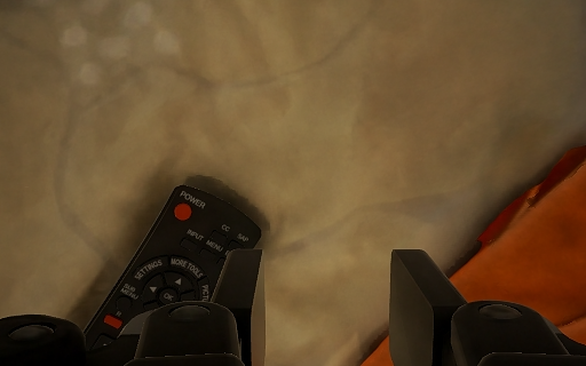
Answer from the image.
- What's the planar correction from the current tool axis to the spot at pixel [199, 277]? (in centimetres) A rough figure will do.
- The gripper should go 5 centimetres left and 5 centimetres down.
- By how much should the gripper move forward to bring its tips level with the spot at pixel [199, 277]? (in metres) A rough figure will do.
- That'd be 0.18 metres.
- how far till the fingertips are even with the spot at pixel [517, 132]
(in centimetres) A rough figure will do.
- 21 centimetres along the approach axis.
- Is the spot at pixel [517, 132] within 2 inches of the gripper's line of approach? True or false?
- False
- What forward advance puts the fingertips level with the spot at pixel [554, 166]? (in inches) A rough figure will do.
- Estimated 8 inches.
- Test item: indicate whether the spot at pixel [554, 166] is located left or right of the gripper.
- Right, as far as I can tell.
